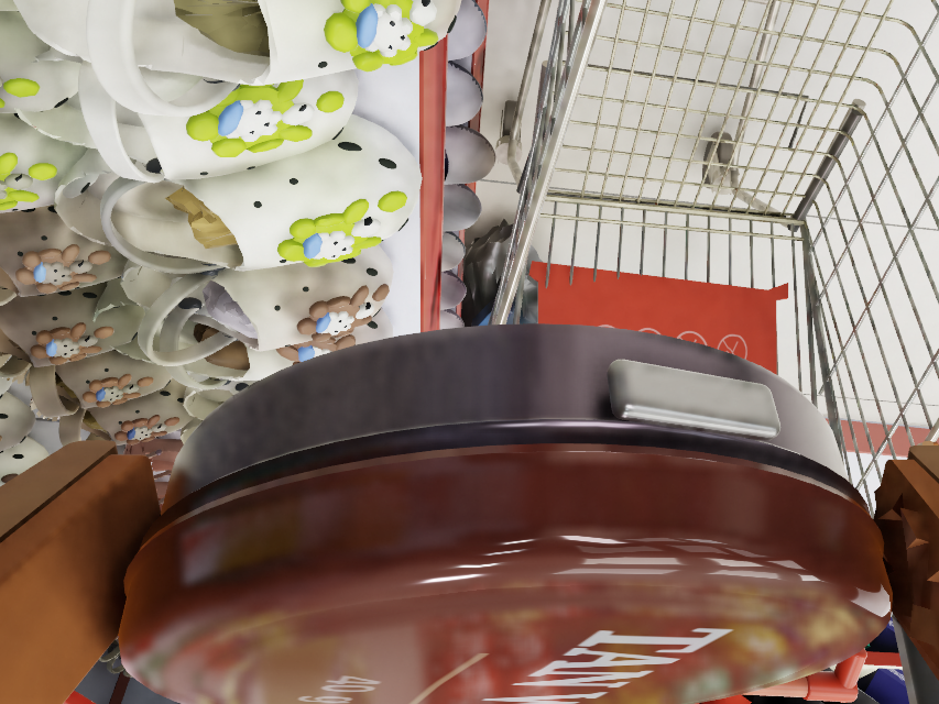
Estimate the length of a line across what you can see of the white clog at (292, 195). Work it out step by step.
Physical size: about 23.1 cm
Endpoints: (66, 224), (421, 179)
Apparent size = sqrt((421 - 66)^2 + (224 - 179)^2) = 358 px
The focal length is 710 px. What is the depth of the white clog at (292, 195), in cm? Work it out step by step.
Distance = focal length * physical size / apparent size = 710 * 23.1 / 358 = 45.8 cm
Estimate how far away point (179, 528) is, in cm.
4.6
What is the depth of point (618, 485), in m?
0.041
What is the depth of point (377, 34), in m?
0.311
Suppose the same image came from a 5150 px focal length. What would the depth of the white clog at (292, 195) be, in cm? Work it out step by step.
Distance = focal length * physical size / apparent size = 5150 * 23.1 / 358 = 332.3 cm
